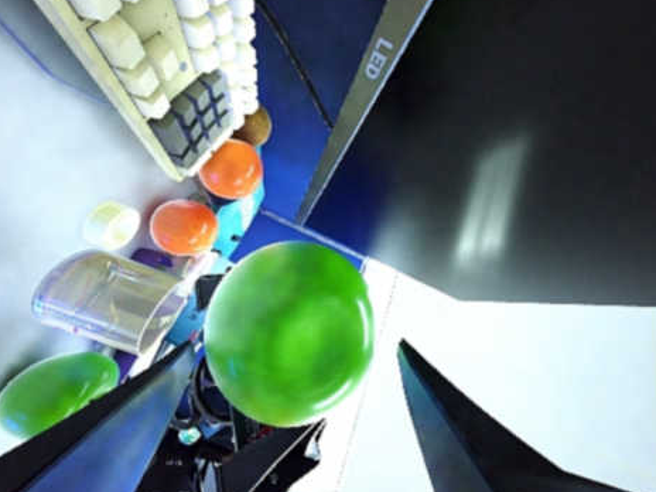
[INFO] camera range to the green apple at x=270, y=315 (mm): 78
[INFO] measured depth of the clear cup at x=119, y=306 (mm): 209
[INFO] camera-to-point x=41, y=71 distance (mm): 146
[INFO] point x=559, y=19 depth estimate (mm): 87
